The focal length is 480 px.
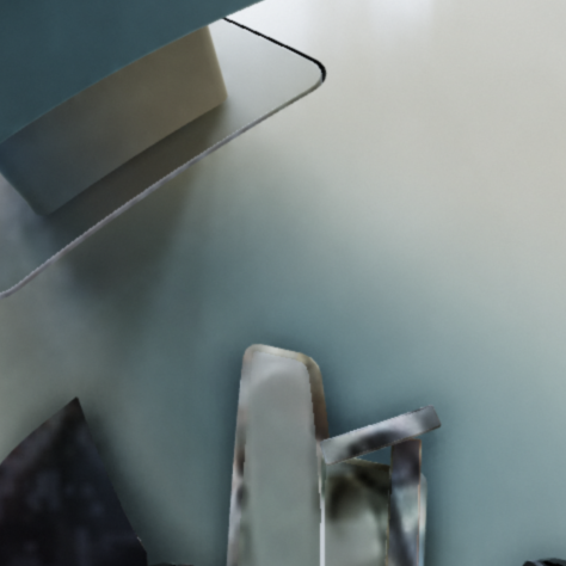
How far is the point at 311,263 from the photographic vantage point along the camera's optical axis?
0.482ft

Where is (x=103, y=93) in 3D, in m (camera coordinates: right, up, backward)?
(-0.067, 0.067, -0.156)

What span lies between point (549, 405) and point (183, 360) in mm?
103

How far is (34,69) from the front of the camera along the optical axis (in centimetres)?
9.2

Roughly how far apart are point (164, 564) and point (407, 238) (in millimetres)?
116

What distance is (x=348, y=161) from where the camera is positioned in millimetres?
169

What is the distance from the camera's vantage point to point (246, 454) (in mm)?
108

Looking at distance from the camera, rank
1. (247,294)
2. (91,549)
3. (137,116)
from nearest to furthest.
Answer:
(91,549) < (247,294) < (137,116)

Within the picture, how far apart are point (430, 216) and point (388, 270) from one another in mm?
26

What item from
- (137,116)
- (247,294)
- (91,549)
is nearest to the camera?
(91,549)

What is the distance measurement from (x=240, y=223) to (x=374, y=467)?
0.297 feet

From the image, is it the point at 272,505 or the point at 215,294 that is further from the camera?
the point at 215,294

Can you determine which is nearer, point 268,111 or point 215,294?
point 215,294

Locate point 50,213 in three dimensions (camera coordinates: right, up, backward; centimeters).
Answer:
(-9.3, 2.5, -17.3)

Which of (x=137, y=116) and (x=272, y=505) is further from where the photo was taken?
(x=137, y=116)

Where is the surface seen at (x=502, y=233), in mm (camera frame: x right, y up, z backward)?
(72, 16, -144)

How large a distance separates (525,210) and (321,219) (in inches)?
2.82

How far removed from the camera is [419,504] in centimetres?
9.5

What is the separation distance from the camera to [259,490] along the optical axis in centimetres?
10.3

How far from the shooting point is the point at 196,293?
14.6 centimetres

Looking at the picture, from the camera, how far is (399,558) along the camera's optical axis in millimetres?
89

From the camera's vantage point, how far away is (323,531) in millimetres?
96
